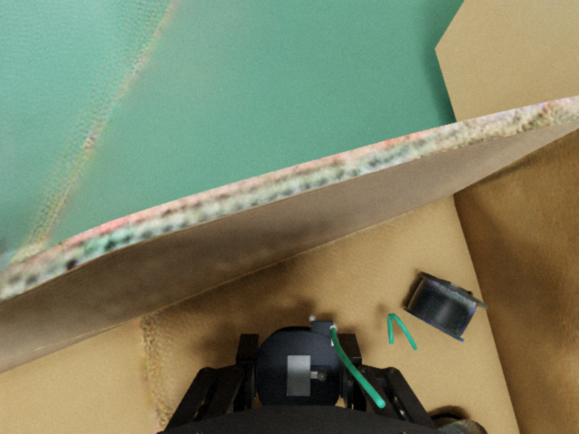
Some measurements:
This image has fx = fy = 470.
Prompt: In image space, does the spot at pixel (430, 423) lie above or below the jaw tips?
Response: below

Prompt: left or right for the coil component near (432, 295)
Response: right

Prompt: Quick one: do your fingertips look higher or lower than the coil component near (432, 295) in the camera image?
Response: lower

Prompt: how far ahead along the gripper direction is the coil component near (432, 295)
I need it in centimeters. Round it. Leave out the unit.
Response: 3

